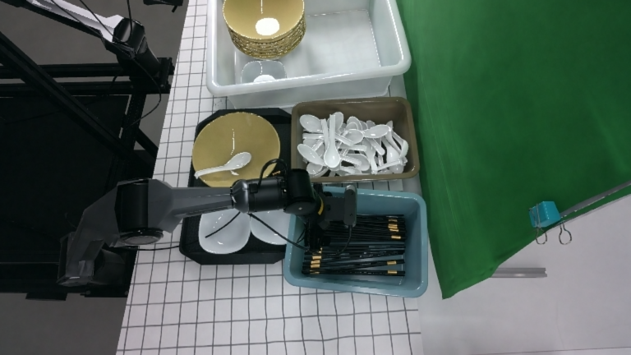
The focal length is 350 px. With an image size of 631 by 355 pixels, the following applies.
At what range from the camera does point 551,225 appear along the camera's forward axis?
15.50 inches

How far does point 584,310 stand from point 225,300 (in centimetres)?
79.1

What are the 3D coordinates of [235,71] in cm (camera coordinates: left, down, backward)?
(23.9, -31.5, -105.8)

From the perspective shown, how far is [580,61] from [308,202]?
0.397 m

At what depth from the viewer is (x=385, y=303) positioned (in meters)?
0.794

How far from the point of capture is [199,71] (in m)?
1.078

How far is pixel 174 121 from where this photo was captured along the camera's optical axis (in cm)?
101.1

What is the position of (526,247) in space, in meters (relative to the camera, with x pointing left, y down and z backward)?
(-0.492, 0.164, -0.828)

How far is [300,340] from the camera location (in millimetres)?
772

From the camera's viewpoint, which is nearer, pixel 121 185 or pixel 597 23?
pixel 597 23

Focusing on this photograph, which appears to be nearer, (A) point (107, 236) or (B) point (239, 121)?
(A) point (107, 236)

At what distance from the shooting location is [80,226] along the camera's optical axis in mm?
575

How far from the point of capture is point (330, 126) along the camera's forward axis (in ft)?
2.918

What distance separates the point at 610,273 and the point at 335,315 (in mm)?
624

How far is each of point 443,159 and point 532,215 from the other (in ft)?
1.062

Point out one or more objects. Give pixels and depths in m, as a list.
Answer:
- piled spoon (309,121): 0.923 m

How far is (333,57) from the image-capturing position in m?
1.061

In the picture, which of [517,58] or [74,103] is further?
[74,103]
